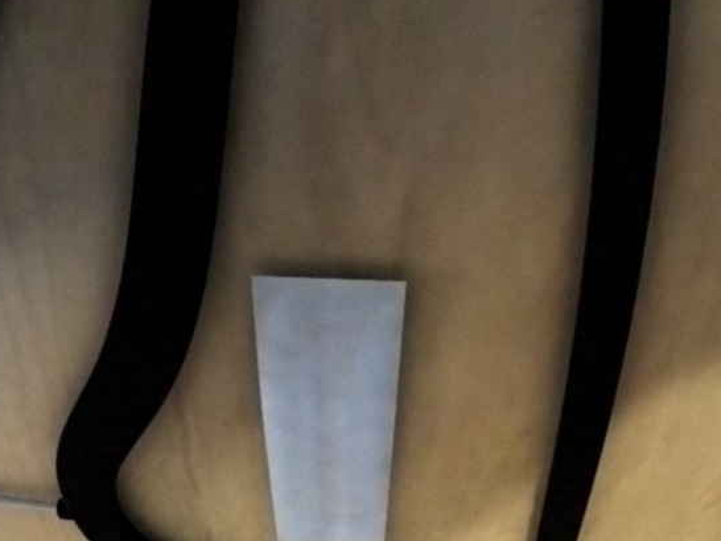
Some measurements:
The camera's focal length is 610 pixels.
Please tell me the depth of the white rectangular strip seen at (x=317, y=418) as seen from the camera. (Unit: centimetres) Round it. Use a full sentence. The range from the camera to the white rectangular strip seen at (x=317, y=418) is 13 centimeters.
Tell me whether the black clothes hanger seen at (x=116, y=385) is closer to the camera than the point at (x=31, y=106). Nope.
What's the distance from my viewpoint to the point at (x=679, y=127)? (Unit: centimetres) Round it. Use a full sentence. From the viewpoint of this photo, the point at (x=679, y=127) is 10 centimeters away.
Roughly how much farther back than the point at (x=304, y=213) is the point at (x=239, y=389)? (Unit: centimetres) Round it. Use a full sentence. Seen from the camera, the point at (x=239, y=389) lies further off than the point at (x=304, y=213) by about 2 centimeters.
